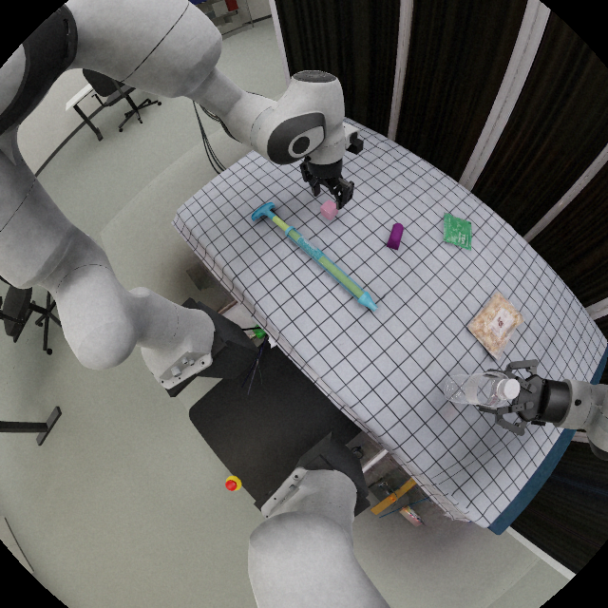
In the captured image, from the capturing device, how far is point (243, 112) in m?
0.342

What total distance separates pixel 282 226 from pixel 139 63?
21.50 inches

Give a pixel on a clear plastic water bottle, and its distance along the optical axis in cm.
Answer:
[461,388], 41.5 cm

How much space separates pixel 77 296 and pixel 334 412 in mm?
973

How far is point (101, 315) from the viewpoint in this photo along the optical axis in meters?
0.252

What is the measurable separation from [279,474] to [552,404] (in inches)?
39.92

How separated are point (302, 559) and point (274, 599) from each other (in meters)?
0.050

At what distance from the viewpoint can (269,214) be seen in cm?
68.7

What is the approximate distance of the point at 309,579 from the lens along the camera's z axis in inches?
5.16

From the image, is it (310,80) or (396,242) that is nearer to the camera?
(310,80)

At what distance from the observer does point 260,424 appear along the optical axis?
1.028 m

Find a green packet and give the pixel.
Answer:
[460,234]

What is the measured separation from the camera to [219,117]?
0.351m

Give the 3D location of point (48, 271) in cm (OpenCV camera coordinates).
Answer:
(-28.7, -3.7, 19.8)

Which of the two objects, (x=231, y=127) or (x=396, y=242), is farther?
(x=396, y=242)

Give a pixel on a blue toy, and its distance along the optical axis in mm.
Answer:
(320,260), 620 mm

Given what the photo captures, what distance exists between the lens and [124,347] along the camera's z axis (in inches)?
11.04

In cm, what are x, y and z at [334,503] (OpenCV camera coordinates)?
(5.2, 33.7, 35.9)

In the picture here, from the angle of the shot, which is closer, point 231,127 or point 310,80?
point 310,80

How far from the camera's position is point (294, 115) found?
12.51 inches
